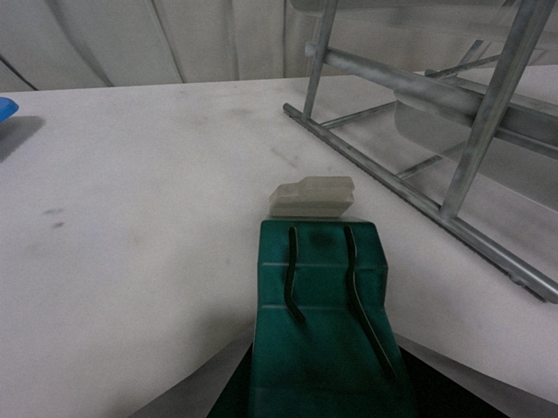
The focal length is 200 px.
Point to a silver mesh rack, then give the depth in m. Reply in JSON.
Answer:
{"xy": [449, 110], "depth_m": 0.108}

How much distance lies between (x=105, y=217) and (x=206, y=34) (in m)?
0.284

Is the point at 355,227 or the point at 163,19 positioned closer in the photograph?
the point at 355,227

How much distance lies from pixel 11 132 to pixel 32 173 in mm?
99

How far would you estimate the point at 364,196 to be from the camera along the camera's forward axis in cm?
15.2

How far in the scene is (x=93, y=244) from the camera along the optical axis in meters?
0.124

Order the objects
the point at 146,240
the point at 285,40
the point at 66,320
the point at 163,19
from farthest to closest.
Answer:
the point at 285,40
the point at 163,19
the point at 146,240
the point at 66,320

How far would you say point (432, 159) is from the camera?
168mm

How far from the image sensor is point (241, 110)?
9.79 inches

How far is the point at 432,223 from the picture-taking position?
0.136m

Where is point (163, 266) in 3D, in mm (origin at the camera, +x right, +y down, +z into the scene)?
(-65, 33, 115)

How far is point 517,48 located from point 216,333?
168 millimetres

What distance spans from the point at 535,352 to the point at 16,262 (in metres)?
0.265

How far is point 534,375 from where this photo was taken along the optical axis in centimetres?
8.4

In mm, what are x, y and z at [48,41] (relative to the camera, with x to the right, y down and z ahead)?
(-300, -218, 265)

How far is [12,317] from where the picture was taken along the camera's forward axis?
98 millimetres

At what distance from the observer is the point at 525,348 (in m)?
0.090

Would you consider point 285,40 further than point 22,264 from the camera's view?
Yes
